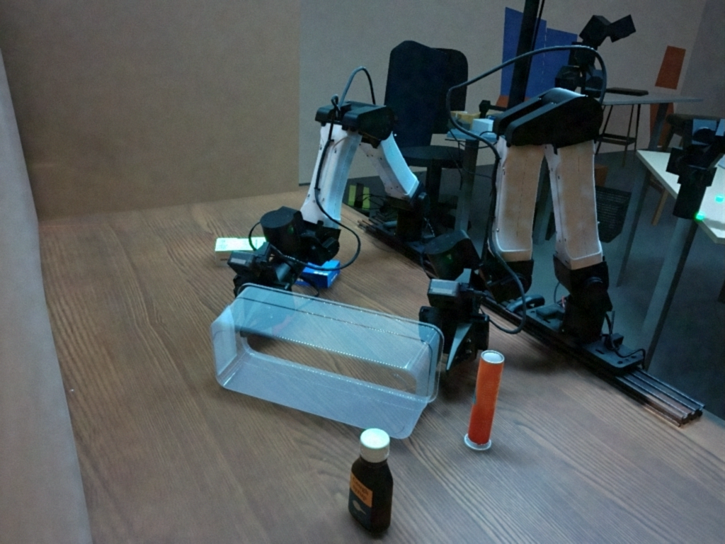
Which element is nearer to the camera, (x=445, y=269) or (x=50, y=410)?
(x=50, y=410)

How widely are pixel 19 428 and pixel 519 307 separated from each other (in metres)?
0.953

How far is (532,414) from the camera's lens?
787mm

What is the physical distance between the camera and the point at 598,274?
0.852 meters

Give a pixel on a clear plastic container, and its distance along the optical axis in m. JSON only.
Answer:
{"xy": [334, 365], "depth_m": 0.699}

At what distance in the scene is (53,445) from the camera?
0.915ft

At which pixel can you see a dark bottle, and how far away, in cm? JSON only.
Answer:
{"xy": [363, 474], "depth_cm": 56.6}

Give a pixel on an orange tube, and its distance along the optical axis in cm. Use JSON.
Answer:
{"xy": [491, 365], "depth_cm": 65.8}

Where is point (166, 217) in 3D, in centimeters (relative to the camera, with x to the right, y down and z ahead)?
(-52.1, -14.6, 146.1)

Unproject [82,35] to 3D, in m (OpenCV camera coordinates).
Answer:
(-0.652, -0.550, 1.283)

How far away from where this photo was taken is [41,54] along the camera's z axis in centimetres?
125.4

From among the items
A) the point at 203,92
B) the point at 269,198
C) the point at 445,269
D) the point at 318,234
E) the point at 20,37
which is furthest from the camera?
the point at 269,198

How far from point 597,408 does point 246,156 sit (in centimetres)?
118.5

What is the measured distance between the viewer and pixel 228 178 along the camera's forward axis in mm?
1608

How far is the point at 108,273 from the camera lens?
112.9 cm

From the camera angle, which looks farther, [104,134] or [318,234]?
[104,134]

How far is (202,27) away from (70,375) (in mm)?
988

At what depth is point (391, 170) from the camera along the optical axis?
44.54 inches

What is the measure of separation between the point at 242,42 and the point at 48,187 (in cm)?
62.3

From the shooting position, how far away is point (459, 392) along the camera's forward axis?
82.4 centimetres
